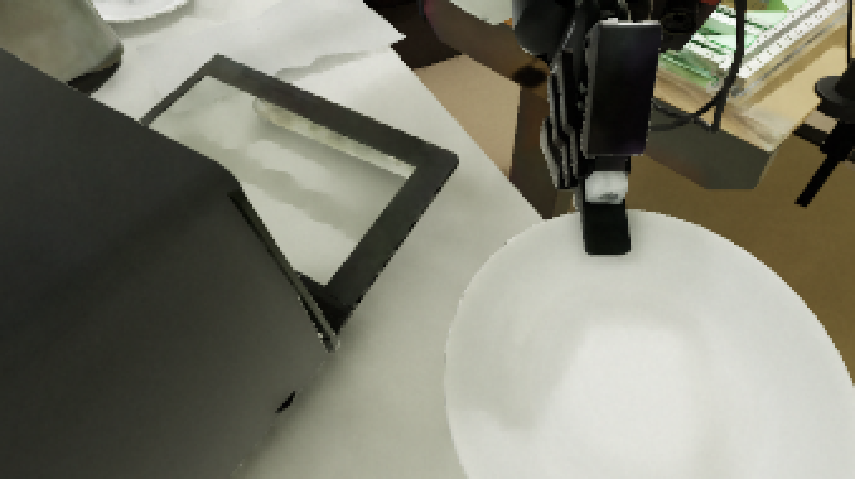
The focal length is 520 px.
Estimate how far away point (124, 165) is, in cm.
19.4
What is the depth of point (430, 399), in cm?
34.5
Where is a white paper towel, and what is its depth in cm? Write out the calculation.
Position in the image: (283, 34)
Edges: (146, 69), (372, 12)
Size in the image = sqrt((372 - 146)^2 + (69 - 12)^2) = 233 px
Actual size: about 27.4 cm
Depth = focal length * actual size / size in the image = 520 * 27.4 / 233 = 61.2 cm
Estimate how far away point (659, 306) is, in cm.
24.8
